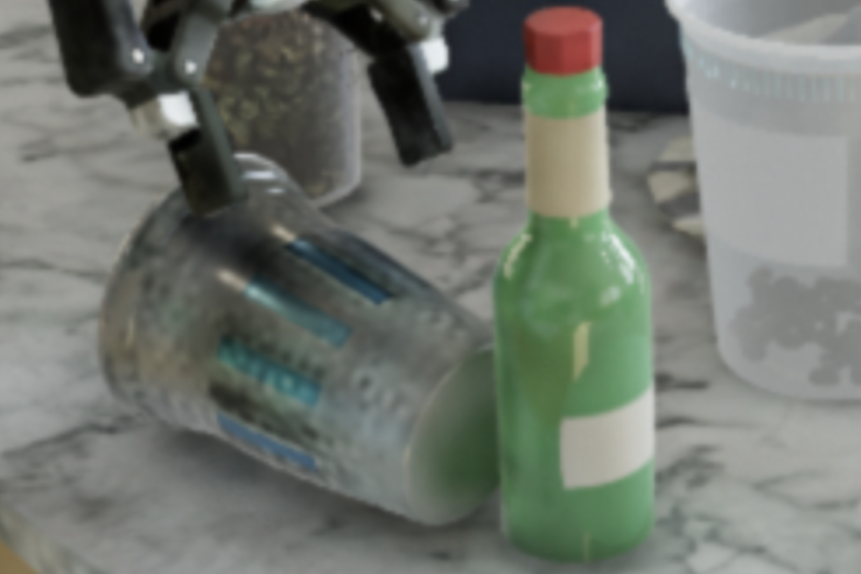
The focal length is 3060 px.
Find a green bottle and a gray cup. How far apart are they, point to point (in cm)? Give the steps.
Green bottle: at (551, 414), depth ≈ 94.0 cm
Gray cup: at (316, 323), depth ≈ 96.6 cm
Offset in the image plane ≈ 8.2 cm
Depth offset = 96.6 - 94.0 = 2.6 cm
Total distance = sqrt(offset in the image plane^2 + depth offset^2) = sqrt(8.2^2 + 2.6^2) = 8.6 cm
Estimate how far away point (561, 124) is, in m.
0.907
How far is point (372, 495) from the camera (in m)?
0.970
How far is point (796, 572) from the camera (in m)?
0.965
